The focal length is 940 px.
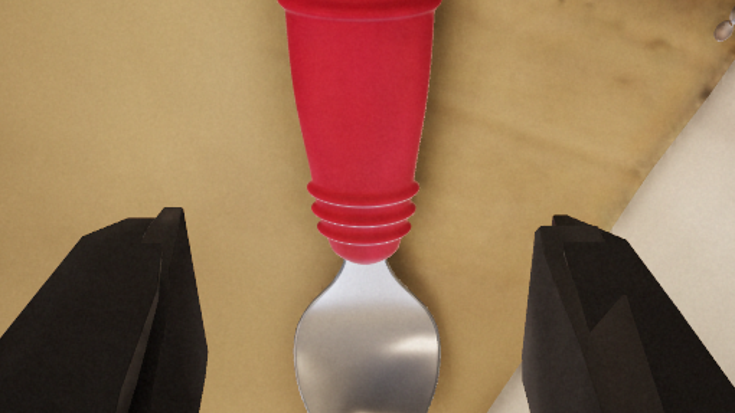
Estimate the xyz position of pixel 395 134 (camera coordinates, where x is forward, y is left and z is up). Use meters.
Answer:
(0.151, -0.005, 0.012)

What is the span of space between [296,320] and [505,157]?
0.06 m

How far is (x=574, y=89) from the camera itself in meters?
0.16

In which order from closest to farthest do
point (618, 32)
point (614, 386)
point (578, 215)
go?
point (614, 386)
point (618, 32)
point (578, 215)

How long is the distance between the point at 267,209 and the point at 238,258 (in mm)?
13

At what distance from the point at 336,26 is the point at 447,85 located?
0.101 ft

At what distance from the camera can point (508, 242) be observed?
18.3 centimetres

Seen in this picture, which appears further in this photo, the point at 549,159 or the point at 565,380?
the point at 549,159

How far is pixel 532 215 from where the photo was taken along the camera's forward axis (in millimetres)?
179

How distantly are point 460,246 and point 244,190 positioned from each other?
1.70 inches

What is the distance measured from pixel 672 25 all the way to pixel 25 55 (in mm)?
109

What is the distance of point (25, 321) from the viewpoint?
92 mm

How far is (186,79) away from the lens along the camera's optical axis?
163 mm

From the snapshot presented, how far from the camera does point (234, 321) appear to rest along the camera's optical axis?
0.19 m

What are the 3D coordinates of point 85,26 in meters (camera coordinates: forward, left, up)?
(0.158, 0.047, 0.030)

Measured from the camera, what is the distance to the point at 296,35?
0.14 m

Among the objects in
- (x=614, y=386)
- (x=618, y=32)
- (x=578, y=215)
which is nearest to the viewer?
(x=614, y=386)

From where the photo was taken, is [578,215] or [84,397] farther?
[578,215]

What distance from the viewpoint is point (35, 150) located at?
0.563 ft

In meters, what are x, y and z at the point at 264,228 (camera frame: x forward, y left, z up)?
(0.181, 0.020, -0.004)

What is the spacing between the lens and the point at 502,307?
0.19 m

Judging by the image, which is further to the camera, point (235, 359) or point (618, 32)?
point (235, 359)
